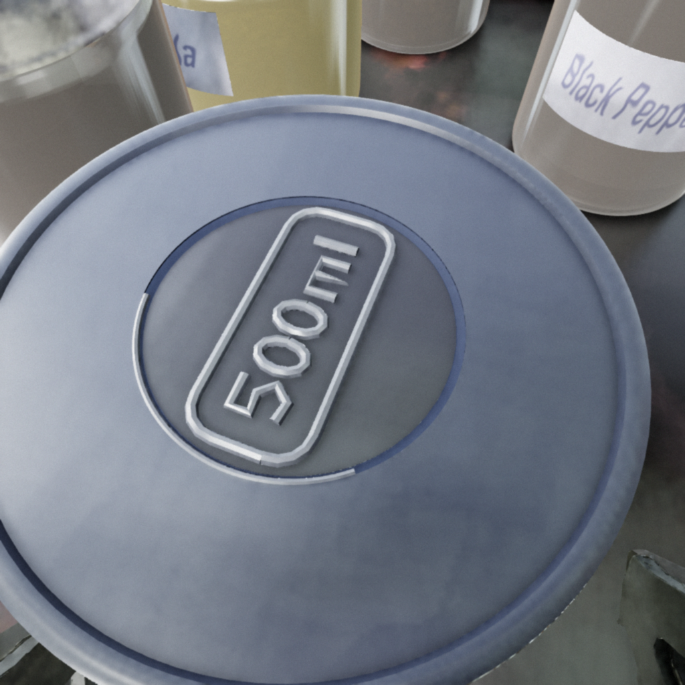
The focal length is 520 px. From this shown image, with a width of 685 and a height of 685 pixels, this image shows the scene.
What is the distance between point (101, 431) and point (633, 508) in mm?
156

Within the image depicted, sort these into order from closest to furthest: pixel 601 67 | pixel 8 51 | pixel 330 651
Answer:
1. pixel 330 651
2. pixel 8 51
3. pixel 601 67

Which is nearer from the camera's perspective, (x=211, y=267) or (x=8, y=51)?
(x=211, y=267)

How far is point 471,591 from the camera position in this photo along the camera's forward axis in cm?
5.2

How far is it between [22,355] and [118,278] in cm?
1.5

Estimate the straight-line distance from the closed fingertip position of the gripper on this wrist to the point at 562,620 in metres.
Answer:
0.08

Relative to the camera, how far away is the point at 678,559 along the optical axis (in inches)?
5.90

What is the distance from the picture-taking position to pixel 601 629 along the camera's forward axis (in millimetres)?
142

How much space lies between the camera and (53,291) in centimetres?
7.0

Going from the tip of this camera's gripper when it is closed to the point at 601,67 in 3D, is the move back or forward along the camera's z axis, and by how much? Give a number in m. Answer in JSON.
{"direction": "forward", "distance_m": 0.072}

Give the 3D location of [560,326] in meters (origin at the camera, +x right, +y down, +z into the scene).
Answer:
(0.028, -0.002, 0.067)

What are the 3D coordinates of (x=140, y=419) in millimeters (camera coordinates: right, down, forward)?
(-24, 9, 62)

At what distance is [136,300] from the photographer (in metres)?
0.07

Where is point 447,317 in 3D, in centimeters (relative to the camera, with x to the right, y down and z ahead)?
(1.4, -0.3, 6.9)

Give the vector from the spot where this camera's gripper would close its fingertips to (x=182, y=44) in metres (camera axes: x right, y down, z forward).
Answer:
(-0.060, -0.149, 0.087)

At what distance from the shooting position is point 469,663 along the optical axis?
0.05 m

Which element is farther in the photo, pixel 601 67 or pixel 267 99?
pixel 601 67

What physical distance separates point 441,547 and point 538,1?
32.8cm

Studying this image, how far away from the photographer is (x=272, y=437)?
0.06m

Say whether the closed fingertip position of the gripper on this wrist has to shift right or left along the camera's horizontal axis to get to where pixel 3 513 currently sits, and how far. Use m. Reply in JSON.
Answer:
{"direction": "left", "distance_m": 0.041}

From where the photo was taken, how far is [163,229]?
2.97 inches

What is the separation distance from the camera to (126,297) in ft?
0.23

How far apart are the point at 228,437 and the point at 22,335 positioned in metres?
0.03

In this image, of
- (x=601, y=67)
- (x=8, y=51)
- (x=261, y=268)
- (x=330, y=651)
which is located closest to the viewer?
(x=330, y=651)

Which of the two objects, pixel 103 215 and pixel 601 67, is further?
pixel 601 67

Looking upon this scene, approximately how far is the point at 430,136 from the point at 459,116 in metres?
0.18
